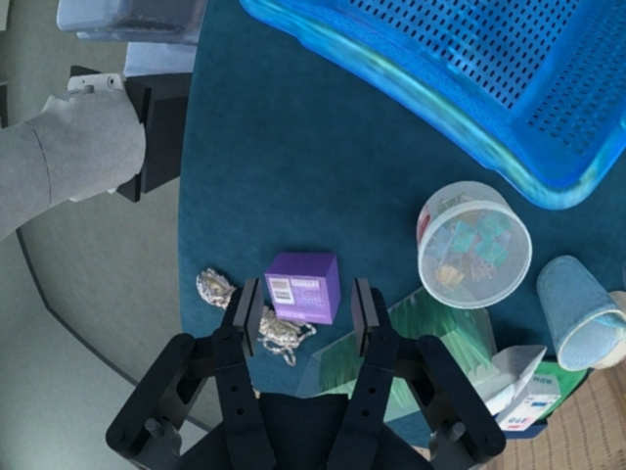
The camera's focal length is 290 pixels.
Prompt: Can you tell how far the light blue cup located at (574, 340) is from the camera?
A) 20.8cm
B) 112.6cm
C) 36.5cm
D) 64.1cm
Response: A) 20.8cm

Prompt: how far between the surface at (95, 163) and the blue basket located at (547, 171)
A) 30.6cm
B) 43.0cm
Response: B) 43.0cm

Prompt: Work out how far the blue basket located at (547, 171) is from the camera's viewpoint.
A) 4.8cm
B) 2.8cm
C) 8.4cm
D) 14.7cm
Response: D) 14.7cm

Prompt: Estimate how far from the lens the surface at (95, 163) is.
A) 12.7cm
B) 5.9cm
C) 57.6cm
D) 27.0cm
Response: D) 27.0cm

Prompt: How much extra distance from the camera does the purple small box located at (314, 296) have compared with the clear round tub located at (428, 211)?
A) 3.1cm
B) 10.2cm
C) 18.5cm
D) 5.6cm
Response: D) 5.6cm

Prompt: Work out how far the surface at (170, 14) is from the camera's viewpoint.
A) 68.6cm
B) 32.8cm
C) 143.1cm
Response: B) 32.8cm

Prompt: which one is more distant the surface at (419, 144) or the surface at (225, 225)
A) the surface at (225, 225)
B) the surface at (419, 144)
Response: A) the surface at (225, 225)

